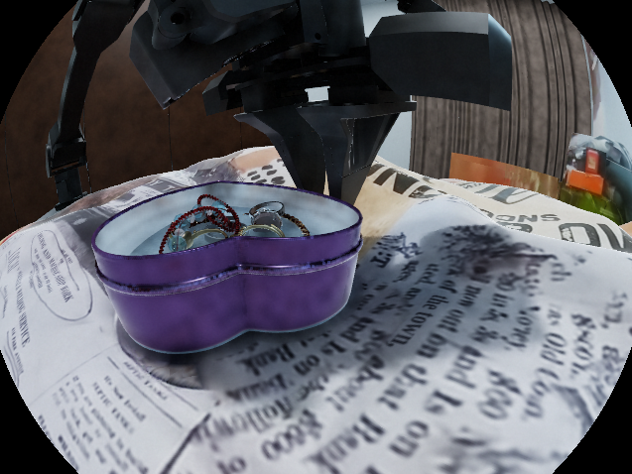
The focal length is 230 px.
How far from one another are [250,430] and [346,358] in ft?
0.115

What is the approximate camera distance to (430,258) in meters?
0.096

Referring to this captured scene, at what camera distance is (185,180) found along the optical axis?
23.2cm

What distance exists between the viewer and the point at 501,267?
6.8 cm

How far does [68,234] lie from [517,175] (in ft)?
6.414

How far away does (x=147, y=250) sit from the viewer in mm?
81

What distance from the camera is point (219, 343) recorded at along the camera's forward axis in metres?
0.066

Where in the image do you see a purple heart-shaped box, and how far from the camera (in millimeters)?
(204,285), 55 millimeters

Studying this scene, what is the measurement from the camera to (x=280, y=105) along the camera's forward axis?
0.386ft

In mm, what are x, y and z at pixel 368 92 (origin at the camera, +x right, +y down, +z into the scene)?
(20, -54, 73)

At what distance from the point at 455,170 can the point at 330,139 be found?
1767 mm

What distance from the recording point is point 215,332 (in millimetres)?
63

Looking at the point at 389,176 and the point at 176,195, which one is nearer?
the point at 176,195

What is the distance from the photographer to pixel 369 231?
0.143 m

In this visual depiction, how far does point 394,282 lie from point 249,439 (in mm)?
82

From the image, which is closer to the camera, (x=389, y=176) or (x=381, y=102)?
(x=381, y=102)

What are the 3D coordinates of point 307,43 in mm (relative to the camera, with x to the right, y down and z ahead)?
(-3, -69, 62)

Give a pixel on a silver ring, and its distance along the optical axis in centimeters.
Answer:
(271, 218), 10.2 centimeters

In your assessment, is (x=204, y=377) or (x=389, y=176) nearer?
(x=204, y=377)
